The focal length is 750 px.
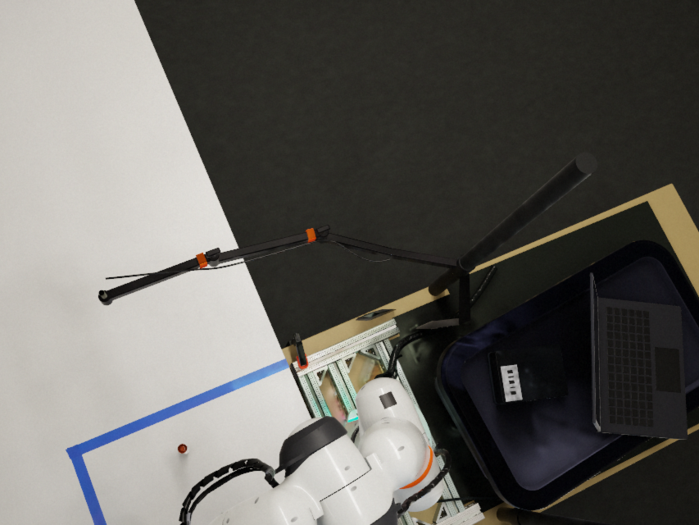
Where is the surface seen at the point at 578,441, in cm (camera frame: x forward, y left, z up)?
(167.6, -50.8, -39.8)

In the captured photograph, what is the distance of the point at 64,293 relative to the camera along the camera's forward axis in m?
1.735

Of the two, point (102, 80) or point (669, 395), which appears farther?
point (102, 80)

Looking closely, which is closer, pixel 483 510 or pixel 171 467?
pixel 171 467

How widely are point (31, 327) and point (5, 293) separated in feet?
0.334

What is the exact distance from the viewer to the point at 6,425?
5.379 ft

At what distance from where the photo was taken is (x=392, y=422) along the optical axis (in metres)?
1.209

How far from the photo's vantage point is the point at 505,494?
1.601m

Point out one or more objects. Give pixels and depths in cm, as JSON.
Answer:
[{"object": "thick cord", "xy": [399, 347], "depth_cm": 181.4}, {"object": "small black box", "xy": [533, 366], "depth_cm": 163.4}, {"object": "laptop", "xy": [645, 371], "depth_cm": 170.9}]

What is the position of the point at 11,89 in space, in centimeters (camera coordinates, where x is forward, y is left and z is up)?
(184.2, 83.1, 42.5)

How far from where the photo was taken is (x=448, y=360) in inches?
64.31

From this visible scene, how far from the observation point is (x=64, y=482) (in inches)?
64.13

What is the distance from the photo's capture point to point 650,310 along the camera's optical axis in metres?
1.752

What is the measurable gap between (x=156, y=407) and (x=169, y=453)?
4.21 inches

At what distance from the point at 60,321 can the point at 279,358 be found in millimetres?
508

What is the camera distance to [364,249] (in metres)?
1.659

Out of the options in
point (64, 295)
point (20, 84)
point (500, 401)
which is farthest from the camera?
point (20, 84)

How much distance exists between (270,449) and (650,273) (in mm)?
985
